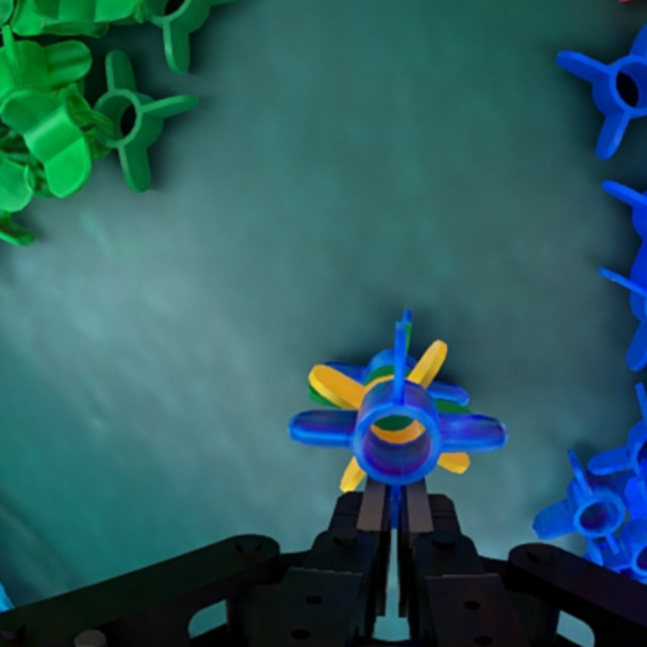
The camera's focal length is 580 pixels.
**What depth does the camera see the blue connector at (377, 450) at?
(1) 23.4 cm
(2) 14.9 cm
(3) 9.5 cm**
(2) 14.9 cm

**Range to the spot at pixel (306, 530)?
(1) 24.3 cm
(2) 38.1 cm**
(1) 24.3 cm

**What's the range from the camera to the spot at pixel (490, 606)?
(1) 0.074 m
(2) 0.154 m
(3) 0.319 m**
(1) 0.074 m

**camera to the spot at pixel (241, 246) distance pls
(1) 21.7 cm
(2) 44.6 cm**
(1) 21.7 cm

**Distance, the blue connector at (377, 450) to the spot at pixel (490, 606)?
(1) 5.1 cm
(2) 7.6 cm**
(2) 7.6 cm

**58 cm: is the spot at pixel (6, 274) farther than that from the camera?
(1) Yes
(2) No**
(2) No

